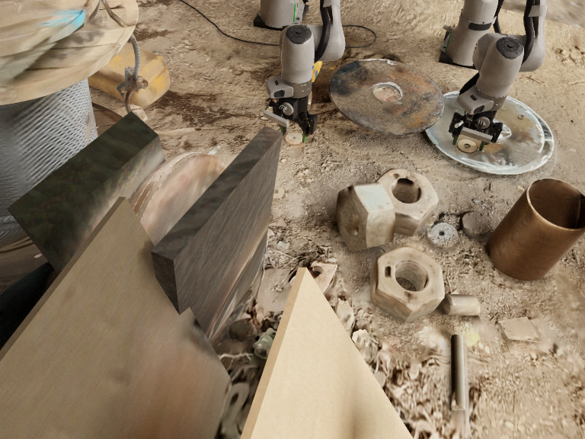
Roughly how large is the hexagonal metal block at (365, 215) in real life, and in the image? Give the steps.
Real size ≈ 15.4 cm
Edge pixels: (359, 184), (372, 246)
Size in the image = √((372 - 359)² + (246 - 184)²) = 63 px
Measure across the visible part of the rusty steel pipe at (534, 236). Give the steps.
Real size ≈ 26.5 cm
Edge pixels: (505, 274), (574, 186)
Size in the image = √((574 - 505)² + (274 - 186)²) = 112 px
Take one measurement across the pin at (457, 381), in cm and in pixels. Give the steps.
Real size ≈ 16.4 cm
Edge pixels: (456, 334), (458, 410)
Size in the image = √((458 - 456)² + (410 - 334)²) = 76 px
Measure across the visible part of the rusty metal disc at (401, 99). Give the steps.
Real size ≈ 37.0 cm
Edge pixels: (329, 85), (443, 108)
Size in the image = √((443 - 329)² + (108 - 85)²) = 116 px
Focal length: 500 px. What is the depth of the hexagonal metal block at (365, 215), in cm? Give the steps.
Distance from the camera = focal length · real size / size in the image = 500 · 15.4 / 63 = 122.2 cm
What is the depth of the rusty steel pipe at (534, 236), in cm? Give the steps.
Distance from the camera = focal length · real size / size in the image = 500 · 26.5 / 112 = 118.3 cm
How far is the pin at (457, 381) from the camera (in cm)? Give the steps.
Distance from the camera = focal length · real size / size in the image = 500 · 16.4 / 76 = 107.9 cm
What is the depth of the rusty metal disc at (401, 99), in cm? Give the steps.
Distance from the camera = focal length · real size / size in the image = 500 · 37.0 / 116 = 159.5 cm
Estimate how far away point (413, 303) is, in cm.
111.3
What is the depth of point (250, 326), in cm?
107.0
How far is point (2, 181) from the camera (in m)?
1.095
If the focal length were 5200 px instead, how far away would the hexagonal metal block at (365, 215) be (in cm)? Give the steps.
Distance from the camera = focal length · real size / size in the image = 5200 · 15.4 / 63 = 1271.1 cm
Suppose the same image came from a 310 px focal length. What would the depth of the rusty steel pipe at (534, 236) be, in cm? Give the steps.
Distance from the camera = focal length · real size / size in the image = 310 · 26.5 / 112 = 73.3 cm
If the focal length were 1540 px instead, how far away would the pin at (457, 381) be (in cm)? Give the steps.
Distance from the camera = focal length · real size / size in the image = 1540 · 16.4 / 76 = 332.3 cm
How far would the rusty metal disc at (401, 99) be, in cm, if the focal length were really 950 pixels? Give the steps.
Distance from the camera = focal length · real size / size in the image = 950 · 37.0 / 116 = 303.0 cm
